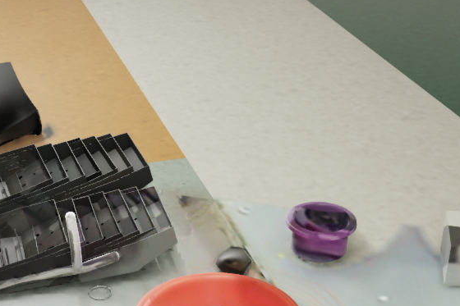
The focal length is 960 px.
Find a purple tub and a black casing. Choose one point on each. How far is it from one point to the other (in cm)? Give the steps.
Purple tub: at (324, 226), depth ≈ 157.2 cm
Black casing: at (117, 202), depth ≈ 155.9 cm
Difference across the image ≈ 33.9 cm
Depth difference = 157.2 - 155.9 = 1.3 cm
Total distance = √(difference across the image² + depth difference²) = √(33.9² + 1.3²) = 33.9 cm
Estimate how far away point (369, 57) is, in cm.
227.6
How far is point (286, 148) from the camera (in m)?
1.86
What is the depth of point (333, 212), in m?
1.55
